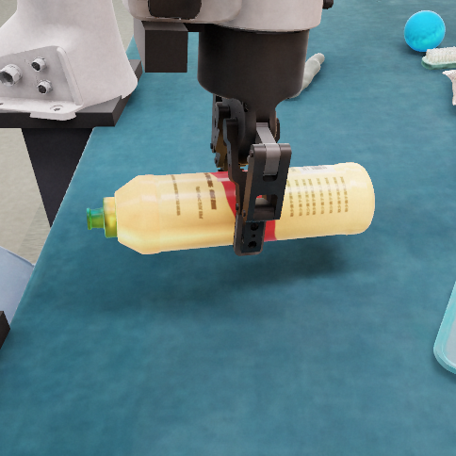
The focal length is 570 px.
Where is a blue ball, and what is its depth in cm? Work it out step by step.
Pixel: (420, 28)
Endpoints: (404, 31), (445, 31)
Apparent span = 445 - 404 = 41 px
Physical span ≈ 6.1 cm
Distance = focal length · physical span / apparent span = 570 · 6.1 / 41 = 84.8 cm
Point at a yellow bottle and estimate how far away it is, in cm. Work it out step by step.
Pixel: (205, 214)
Endpoints: (174, 174), (177, 249)
Apparent span = √((177 - 174)² + (249 - 174)²) = 75 px
Physical span ≈ 5.6 cm
Distance = focal length · physical span / apparent span = 570 · 5.6 / 75 = 42.6 cm
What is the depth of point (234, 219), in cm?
42.1
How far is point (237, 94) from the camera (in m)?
0.370
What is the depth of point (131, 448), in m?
0.364
